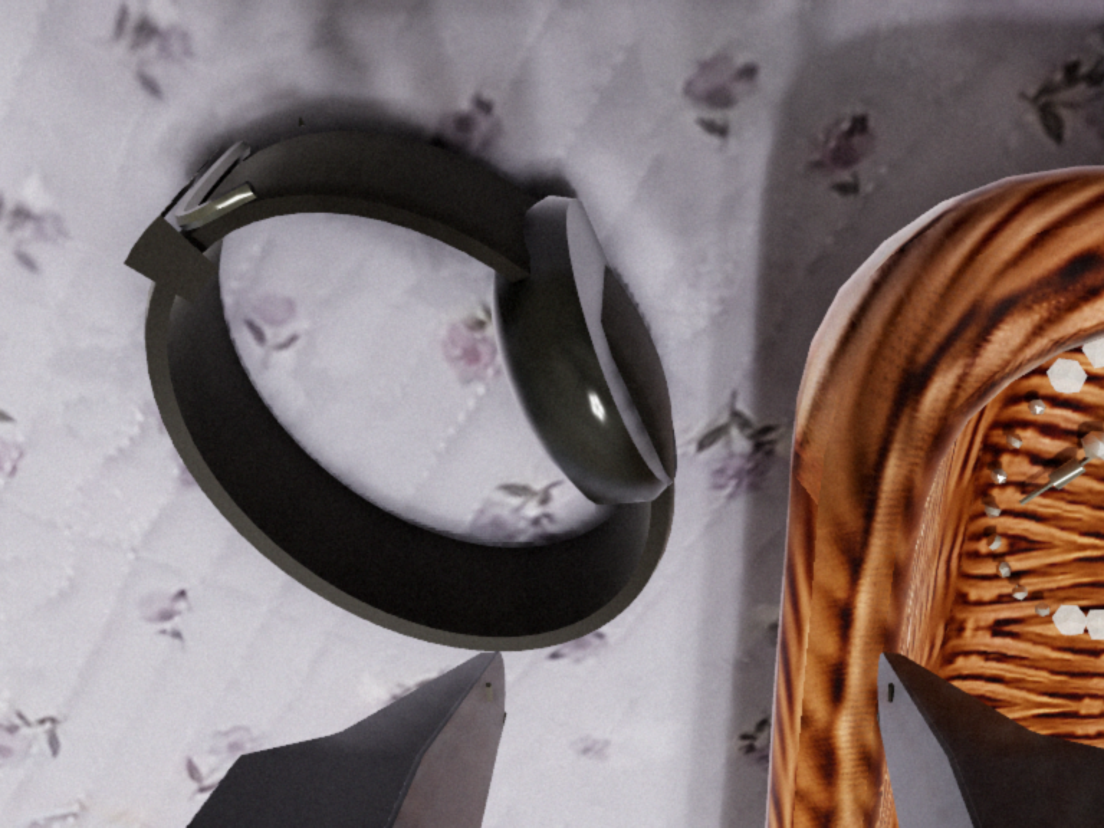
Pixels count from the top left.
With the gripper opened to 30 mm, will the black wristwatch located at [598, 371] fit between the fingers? no
